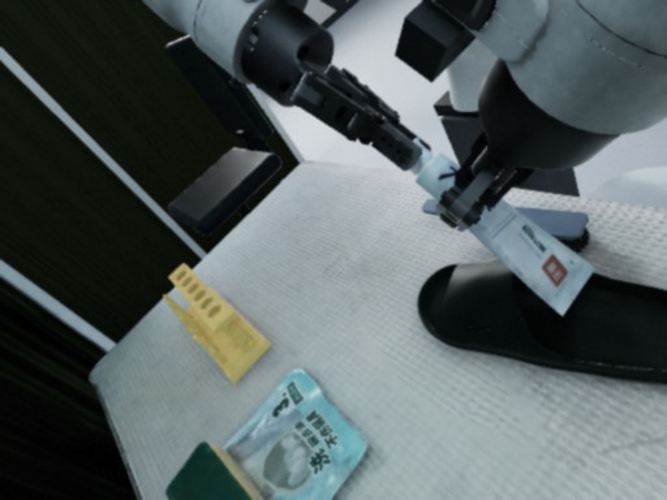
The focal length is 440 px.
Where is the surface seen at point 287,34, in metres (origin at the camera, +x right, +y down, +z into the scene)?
(-0.037, -0.174, 0.354)

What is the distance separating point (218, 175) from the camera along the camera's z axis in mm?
1895

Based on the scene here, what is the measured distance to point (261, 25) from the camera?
1.172 ft

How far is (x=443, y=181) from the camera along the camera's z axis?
35.3cm

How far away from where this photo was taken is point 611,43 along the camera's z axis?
153mm

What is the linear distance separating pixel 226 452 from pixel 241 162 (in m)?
1.508

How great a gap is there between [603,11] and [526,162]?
0.310ft

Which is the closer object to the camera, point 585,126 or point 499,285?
point 585,126

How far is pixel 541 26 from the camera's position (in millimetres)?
170

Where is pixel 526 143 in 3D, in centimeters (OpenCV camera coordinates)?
(9.9, -5.4, 22.4)

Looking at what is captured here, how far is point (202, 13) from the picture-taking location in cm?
36.6

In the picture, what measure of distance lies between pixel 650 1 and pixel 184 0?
0.354m

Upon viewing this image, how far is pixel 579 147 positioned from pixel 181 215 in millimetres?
1747

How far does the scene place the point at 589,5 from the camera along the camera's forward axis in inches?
5.92

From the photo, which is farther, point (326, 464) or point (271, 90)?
point (326, 464)

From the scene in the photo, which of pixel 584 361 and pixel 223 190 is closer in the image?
pixel 584 361

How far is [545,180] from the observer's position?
0.834 m
